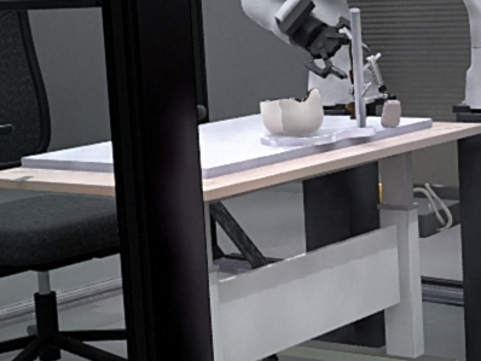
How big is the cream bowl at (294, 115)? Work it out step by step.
Physical size ≈ 12.4 cm
Opposite edges: (263, 123), (322, 108)
Apparent size = √((322 - 263)² + (123 - 108)²) = 61 px
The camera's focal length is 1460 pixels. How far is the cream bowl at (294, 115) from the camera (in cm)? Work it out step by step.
Distance = focal length · physical size / apparent size = 1460 · 12.4 / 61 = 296.8 cm
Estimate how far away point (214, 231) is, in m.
4.852
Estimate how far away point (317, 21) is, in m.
3.179
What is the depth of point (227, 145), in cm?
300.8
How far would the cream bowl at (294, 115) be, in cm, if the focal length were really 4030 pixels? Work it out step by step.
Distance = focal length · physical size / apparent size = 4030 · 12.4 / 61 = 819.2 cm
